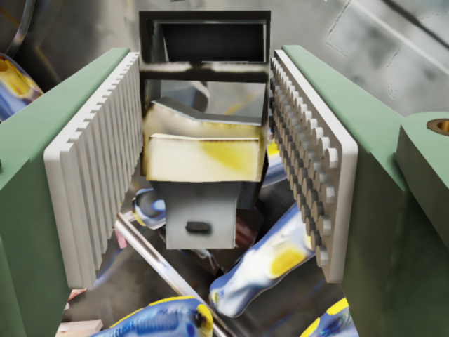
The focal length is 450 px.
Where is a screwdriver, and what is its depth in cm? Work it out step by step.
Location: (276, 250)
Edge pixels: (248, 249), (279, 281)
Apparent size = √((279 − 248)² + (281 − 249)²) = 45 px
Real size ≈ 2.0 cm
Depth = focal length × real size ÷ apparent size = 450 × 2.0 ÷ 45 = 20.0 cm
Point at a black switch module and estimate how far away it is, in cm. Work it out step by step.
Location: (221, 166)
Edge pixels: (203, 248), (204, 10)
Apparent size = √((204 − 203)² + (248 − 10)²) = 238 px
Real size ≈ 6.3 cm
Depth = focal length × real size ÷ apparent size = 450 × 6.3 ÷ 238 = 11.9 cm
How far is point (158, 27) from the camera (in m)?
0.121
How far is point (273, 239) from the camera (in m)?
0.206
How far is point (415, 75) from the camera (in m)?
0.202
